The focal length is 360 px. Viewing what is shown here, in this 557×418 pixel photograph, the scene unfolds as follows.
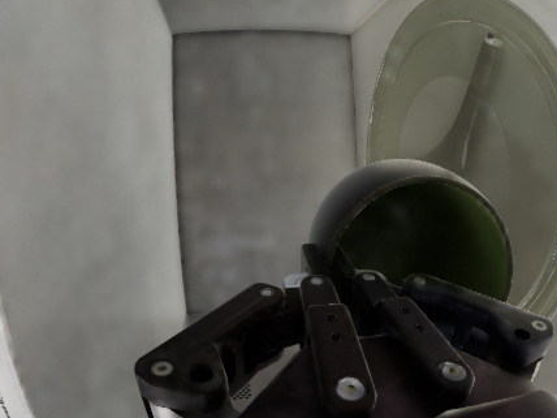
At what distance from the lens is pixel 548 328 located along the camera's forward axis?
0.086 m

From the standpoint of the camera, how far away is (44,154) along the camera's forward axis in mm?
96

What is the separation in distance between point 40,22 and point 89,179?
69 millimetres

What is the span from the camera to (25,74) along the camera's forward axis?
81mm

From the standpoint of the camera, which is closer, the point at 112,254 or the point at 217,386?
the point at 217,386

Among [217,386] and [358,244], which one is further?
[358,244]

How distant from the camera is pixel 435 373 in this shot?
0.071 m

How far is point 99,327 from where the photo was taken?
0.132 meters

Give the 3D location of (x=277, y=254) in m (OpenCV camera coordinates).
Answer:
(-0.001, 0.055, 0.431)

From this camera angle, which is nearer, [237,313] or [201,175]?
[237,313]

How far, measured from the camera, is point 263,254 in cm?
42.8

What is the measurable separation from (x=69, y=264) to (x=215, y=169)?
304 mm

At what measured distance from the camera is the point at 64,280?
0.345 ft

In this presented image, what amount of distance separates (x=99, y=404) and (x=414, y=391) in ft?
0.391

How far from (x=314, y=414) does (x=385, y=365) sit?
26 millimetres

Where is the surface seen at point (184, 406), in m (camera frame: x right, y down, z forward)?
(-0.022, 0.047, 0.074)

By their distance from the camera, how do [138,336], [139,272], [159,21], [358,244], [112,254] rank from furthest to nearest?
[159,21]
[358,244]
[139,272]
[138,336]
[112,254]

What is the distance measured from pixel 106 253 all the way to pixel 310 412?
123 millimetres

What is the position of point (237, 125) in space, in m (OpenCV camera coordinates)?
(-0.047, -0.097, 0.405)

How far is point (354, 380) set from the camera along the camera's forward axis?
0.071 metres

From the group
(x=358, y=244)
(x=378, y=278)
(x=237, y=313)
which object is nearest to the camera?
(x=237, y=313)

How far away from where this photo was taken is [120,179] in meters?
0.182

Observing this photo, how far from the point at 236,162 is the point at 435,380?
363 millimetres
